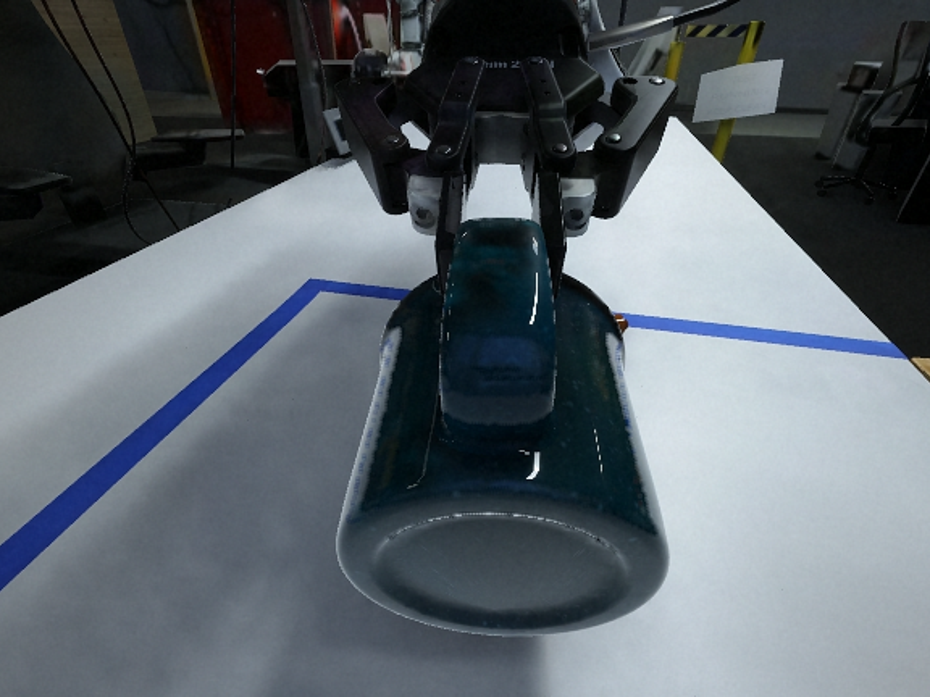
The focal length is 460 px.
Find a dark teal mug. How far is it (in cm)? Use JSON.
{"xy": [441, 521], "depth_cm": 11.6}
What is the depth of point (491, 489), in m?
0.102
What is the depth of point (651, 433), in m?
0.289
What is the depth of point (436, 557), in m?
0.130
